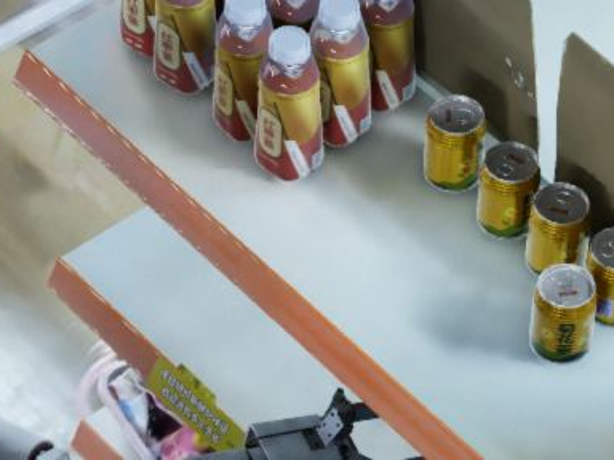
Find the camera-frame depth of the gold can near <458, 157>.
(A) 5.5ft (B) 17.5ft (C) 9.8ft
C
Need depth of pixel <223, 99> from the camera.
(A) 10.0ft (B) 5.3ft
A
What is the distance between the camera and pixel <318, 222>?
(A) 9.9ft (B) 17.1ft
A
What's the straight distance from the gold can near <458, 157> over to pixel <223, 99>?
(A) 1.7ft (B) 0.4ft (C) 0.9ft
C
